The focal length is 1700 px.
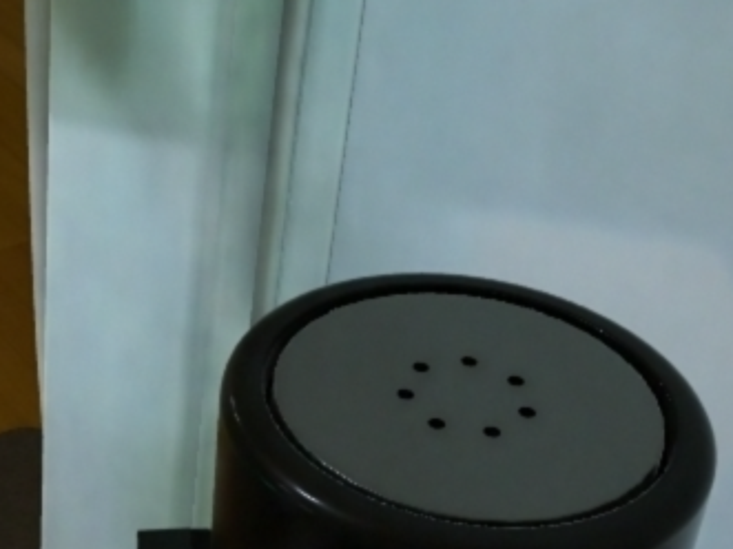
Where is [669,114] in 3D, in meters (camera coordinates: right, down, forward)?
(0.045, -0.024, 0.264)

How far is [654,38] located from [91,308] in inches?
7.60

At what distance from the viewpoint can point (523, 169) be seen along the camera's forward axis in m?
0.29

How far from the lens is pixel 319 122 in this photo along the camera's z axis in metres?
0.33

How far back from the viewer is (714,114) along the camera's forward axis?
0.26 metres

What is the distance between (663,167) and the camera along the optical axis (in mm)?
268

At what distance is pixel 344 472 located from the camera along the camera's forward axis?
13.1 cm

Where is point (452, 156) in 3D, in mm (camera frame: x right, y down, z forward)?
(15, -21, 306)

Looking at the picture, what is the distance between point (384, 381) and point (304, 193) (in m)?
0.20

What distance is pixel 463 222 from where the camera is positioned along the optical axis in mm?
309

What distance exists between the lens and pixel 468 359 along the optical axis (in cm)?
14.6

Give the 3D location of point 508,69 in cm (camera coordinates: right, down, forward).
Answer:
(2.3, -3.4, 28.9)

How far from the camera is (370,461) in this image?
5.20 inches

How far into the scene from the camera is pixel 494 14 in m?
0.29
